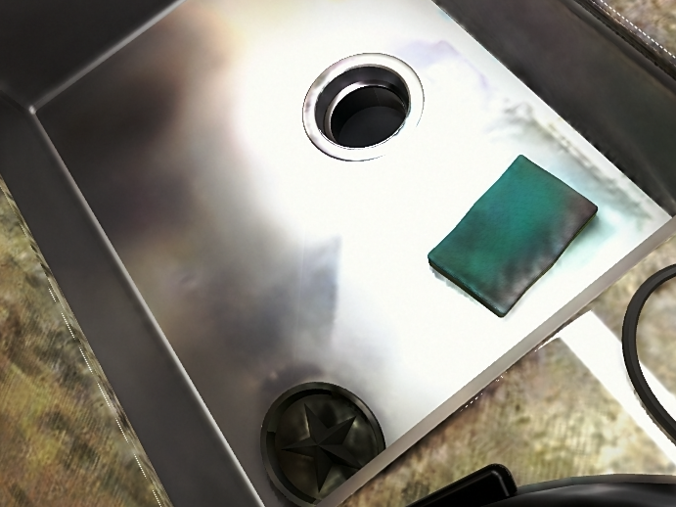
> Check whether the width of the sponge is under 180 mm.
yes
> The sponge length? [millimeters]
114 mm
